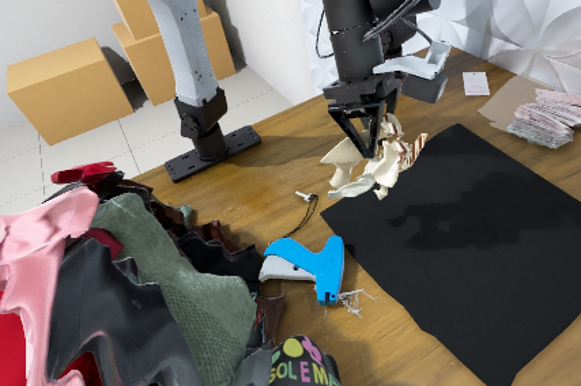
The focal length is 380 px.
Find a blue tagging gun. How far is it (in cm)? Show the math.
Position in the image: (294, 254)
Endpoints: (264, 255), (342, 273)
Apparent size = √((342 - 264)² + (273 - 255)²) = 80 px
Real size ≈ 12.4 cm
Depth = focal length · real size / apparent size = 380 · 12.4 / 80 = 58.9 cm
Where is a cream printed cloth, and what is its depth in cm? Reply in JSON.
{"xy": [388, 169], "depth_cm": 46.7}
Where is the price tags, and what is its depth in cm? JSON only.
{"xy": [570, 99], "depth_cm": 73.6}
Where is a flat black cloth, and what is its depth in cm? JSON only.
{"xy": [486, 267], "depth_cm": 52.9}
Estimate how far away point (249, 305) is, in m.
0.41
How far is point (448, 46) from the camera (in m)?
0.41
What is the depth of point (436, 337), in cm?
47.4
